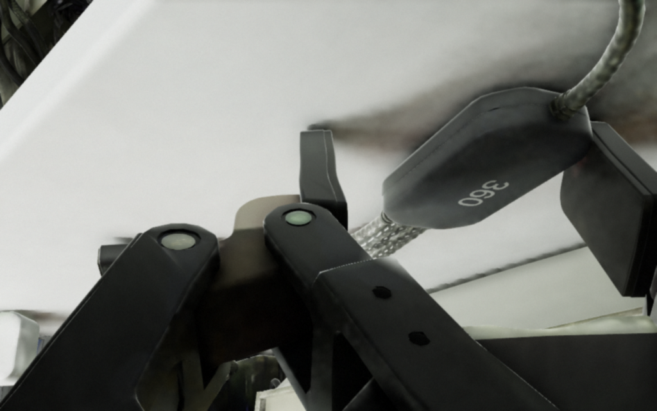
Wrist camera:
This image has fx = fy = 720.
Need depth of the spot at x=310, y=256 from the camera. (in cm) 10.7
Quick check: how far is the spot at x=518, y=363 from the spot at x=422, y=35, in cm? 6.2
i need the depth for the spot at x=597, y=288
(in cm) 19.9
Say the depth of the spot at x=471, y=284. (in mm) 263
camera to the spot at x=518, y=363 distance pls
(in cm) 8.9
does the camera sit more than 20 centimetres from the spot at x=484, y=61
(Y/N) N
